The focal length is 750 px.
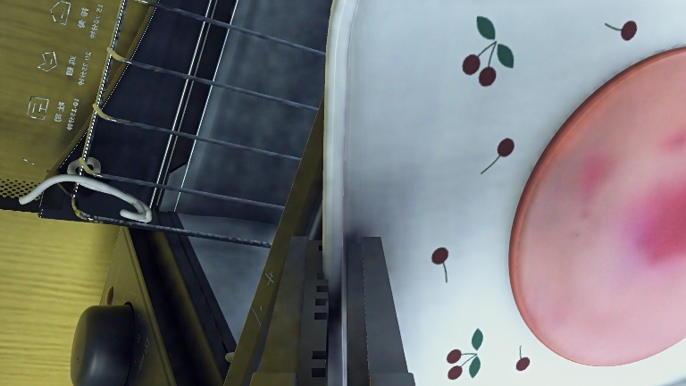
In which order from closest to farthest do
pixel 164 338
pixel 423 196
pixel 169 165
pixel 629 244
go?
pixel 423 196 < pixel 629 244 < pixel 164 338 < pixel 169 165

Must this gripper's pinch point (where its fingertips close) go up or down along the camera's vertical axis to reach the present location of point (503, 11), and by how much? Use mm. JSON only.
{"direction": "up", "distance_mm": 49}

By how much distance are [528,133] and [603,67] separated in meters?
0.021

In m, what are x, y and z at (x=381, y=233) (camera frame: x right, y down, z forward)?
(0.008, 0.008, 0.153)

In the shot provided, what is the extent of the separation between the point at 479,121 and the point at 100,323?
191 millimetres

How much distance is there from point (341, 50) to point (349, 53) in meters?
0.022

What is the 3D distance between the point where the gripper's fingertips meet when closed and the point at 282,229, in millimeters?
43

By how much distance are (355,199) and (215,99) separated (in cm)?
18.4

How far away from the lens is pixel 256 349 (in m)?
0.187

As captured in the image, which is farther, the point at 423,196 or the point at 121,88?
the point at 121,88

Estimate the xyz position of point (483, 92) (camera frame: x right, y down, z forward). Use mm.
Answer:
(28, -20, 149)

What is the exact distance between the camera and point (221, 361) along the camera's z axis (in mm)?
233

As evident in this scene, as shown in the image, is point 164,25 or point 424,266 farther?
point 164,25

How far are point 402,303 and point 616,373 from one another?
2.97 inches

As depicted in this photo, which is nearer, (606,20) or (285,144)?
(606,20)

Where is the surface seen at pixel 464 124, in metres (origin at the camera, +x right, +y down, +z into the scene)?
(0.025, -0.014, 0.151)

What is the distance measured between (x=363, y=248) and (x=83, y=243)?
0.846ft

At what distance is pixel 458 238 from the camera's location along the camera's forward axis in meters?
0.162

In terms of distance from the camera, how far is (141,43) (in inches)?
11.69

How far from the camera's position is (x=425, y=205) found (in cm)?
15.5

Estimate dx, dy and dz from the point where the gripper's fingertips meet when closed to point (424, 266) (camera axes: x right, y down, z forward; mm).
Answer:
(19, 2, 16)

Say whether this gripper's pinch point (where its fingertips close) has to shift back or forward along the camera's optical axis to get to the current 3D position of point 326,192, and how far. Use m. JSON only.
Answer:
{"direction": "back", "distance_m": 0.021}

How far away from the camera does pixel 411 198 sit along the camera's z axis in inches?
6.02

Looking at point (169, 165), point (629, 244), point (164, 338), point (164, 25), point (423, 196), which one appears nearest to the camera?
point (423, 196)

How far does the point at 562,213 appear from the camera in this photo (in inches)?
6.54

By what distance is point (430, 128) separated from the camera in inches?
5.82

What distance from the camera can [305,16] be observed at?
1.063 ft
